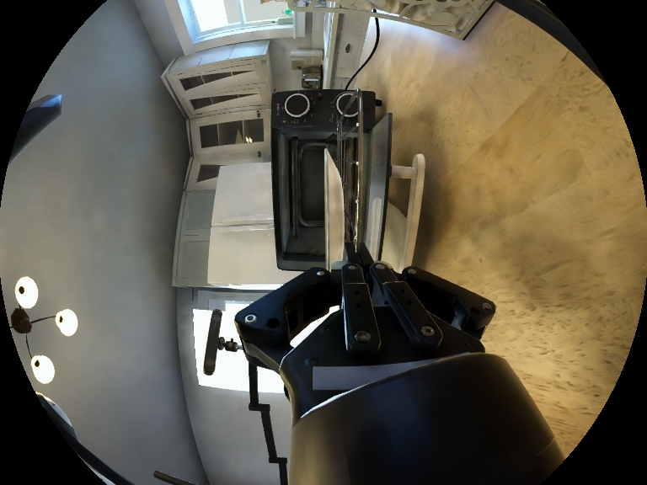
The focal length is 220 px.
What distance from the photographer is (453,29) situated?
10.5 cm

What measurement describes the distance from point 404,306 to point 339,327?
0.029m

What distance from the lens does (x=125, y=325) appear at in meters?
1.167

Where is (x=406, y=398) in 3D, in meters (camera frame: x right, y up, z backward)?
(0.015, -0.029, -0.033)

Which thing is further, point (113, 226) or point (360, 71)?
point (113, 226)

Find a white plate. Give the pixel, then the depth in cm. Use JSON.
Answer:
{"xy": [331, 255], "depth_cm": 19.4}

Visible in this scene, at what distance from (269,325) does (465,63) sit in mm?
251

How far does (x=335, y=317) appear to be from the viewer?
0.091 meters

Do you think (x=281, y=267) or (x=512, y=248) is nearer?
(x=512, y=248)

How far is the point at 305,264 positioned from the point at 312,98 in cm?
32.8

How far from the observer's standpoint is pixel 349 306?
0.289 ft

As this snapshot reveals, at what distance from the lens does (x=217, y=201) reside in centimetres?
151.6

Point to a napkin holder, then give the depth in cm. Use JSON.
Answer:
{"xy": [464, 34], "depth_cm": 10.7}

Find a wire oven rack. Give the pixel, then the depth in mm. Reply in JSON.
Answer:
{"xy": [360, 129], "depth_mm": 120}

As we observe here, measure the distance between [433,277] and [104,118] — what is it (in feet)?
6.447

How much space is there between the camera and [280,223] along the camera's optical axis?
43.6 cm

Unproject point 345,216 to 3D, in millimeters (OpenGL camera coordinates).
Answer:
(54, 62, -535)

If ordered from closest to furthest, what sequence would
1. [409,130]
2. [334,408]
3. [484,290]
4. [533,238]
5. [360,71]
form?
[334,408], [533,238], [484,290], [409,130], [360,71]

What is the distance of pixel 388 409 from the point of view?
3.2 cm

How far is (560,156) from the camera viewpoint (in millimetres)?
68
